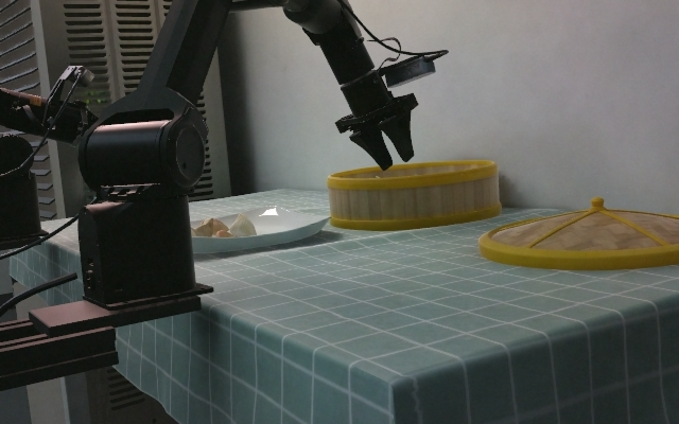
[request] The yellow rimmed steamer lid at pixel (595, 237) closer than 2000 mm to the lens?
[reply] Yes
[request] What's the distance from my viewpoint to point (481, 404)?
[reply] 536 mm
[request] Depth-wise, which is further back, point (233, 354) or point (419, 423)?
[reply] Point (233, 354)
